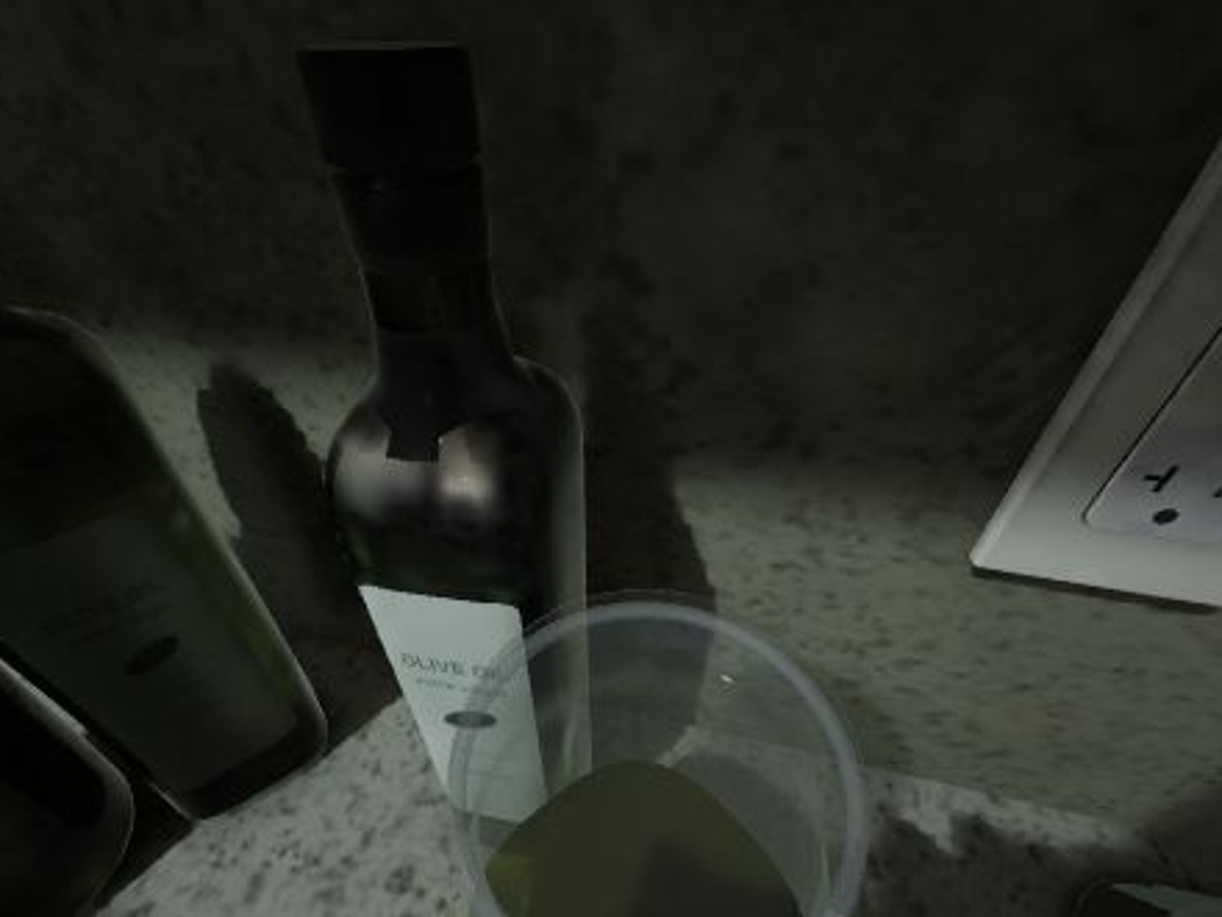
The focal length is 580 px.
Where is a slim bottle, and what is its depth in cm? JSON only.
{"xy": [465, 509], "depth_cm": 11.7}
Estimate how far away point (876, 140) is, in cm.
12.6
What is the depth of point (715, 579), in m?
0.225
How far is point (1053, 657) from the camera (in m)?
0.207
